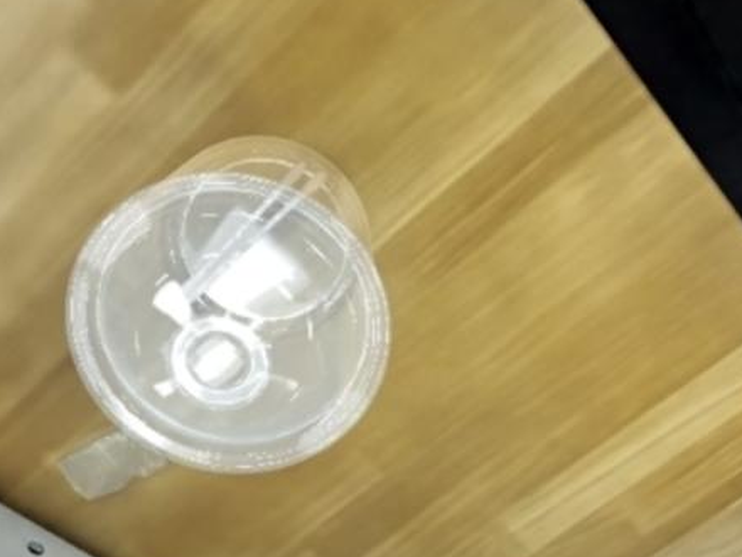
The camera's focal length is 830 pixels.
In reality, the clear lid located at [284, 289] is 3.6 in wide.
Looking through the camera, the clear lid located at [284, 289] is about 8.8 in away.
